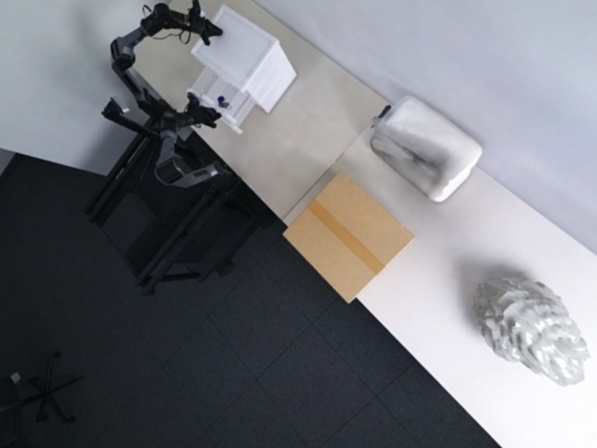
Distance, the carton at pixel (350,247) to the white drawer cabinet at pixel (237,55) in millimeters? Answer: 931
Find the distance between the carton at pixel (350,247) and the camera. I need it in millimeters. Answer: 1047
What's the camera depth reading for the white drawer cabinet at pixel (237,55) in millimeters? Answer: 1253
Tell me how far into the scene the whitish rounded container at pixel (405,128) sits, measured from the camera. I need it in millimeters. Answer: 972
